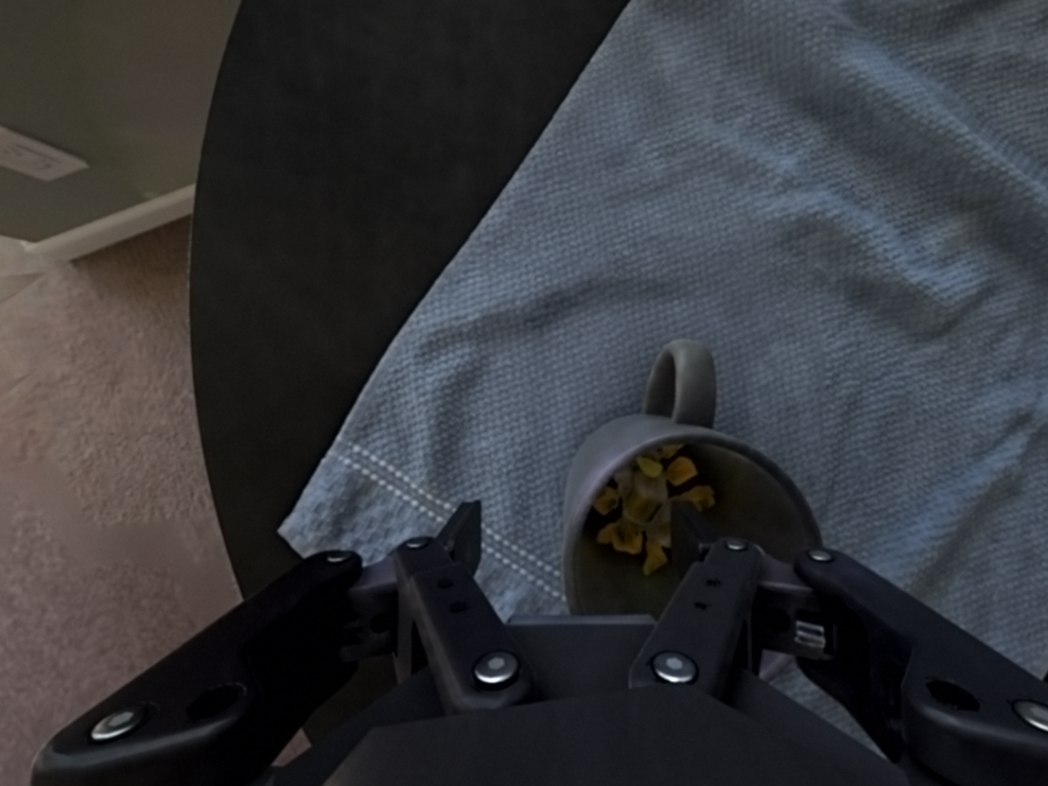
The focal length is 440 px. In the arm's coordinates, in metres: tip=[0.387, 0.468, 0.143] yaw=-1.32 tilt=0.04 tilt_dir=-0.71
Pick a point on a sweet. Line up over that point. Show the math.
Sweet: at (643, 504)
Where the gripper would land: (571, 470)
Error right in the picture ≈ 0.031 m
Error up in the picture ≈ -0.006 m
Picture right, in the arm's axes = (cos(yaw), sin(yaw)) = (cos(-1.32), sin(-1.32)) = (0.248, -0.969)
Picture up, in the arm's axes = (-sin(yaw), cos(yaw)) = (0.969, 0.248)
Move = error right × picture right + error up × picture up = 0.031 × (0.248, -0.969) + (-0.006) × (0.969, 0.248) = (0.002, -0.032) m
New position = tip + move = (0.387, 0.468) + (0.002, -0.032) = (0.389, 0.436) m
Length of the move = √(0.002² + (-0.032)²) = 0.032 m
Lined up already (within 0.02 m)? 0.032 ≥ 0.02, so no
